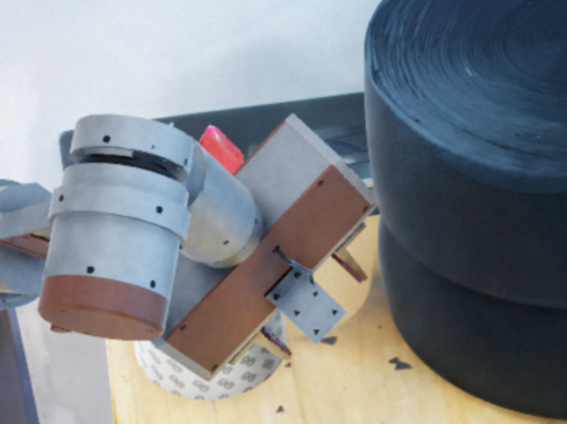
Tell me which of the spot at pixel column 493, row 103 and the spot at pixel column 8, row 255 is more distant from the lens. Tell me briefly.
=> The spot at pixel column 493, row 103 is deeper.
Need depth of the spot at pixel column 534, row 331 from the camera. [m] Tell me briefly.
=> The spot at pixel column 534, row 331 sits about 1.46m away.
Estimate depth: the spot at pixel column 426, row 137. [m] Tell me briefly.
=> The depth is 1.39m.
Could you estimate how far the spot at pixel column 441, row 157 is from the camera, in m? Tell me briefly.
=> 1.38m or so.
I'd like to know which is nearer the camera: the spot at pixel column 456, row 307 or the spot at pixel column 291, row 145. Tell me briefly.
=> I'd say the spot at pixel column 291, row 145.
